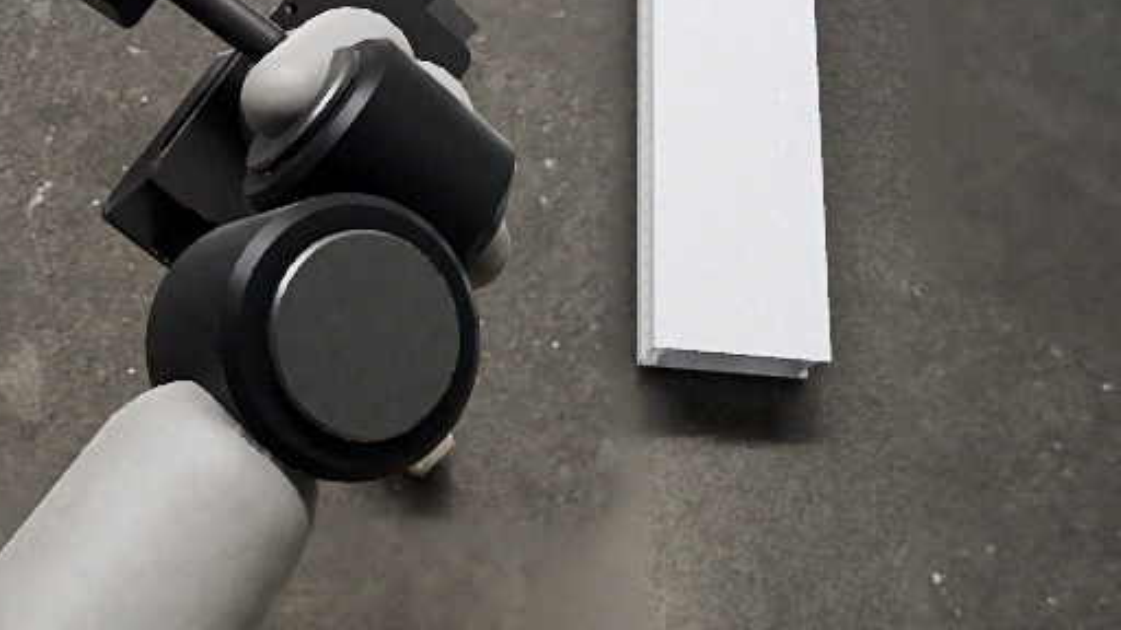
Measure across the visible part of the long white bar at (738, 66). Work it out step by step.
Physical span ≈ 9.1 cm
Endpoints: (637, 66), (816, 66)
Span in pixels = 816 - 637 = 179 px
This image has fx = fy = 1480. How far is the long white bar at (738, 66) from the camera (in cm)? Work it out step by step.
Distance = focal length × physical span / span in pixels = 1480 × 9.1 / 179 = 75.2 cm
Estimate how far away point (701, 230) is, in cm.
71.5
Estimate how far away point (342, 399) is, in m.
0.315
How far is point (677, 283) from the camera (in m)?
0.704
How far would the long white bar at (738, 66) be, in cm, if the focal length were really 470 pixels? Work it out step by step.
Distance = focal length × physical span / span in pixels = 470 × 9.1 / 179 = 23.9 cm
